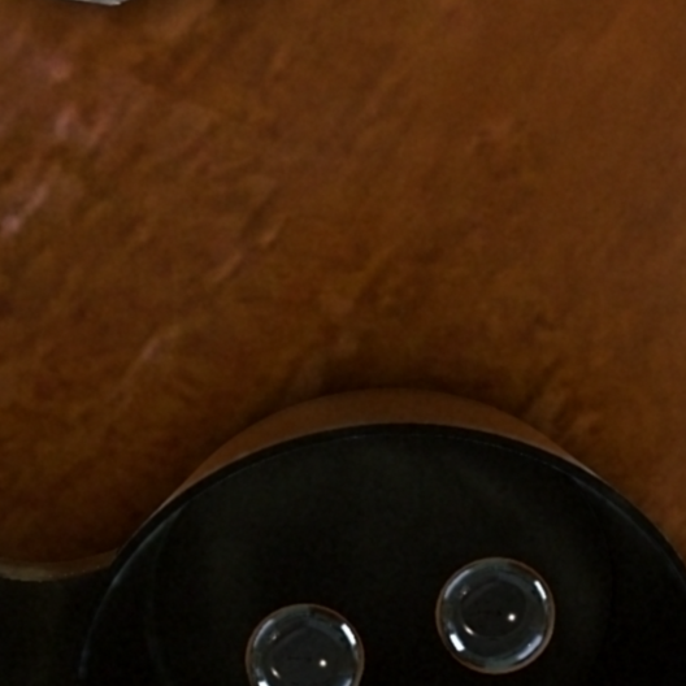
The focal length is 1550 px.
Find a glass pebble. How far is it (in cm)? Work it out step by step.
Location: (287, 648)
Endpoints: (245, 661), (363, 661)
Span in the image = 363 − 245 = 118 px
True span ≈ 1.8 cm
Distance = focal length × true span ÷ span in the image = 1550 × 1.8 ÷ 118 = 23.6 cm
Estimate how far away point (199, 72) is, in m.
0.22
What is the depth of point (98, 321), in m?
0.23
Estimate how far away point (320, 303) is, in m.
0.23
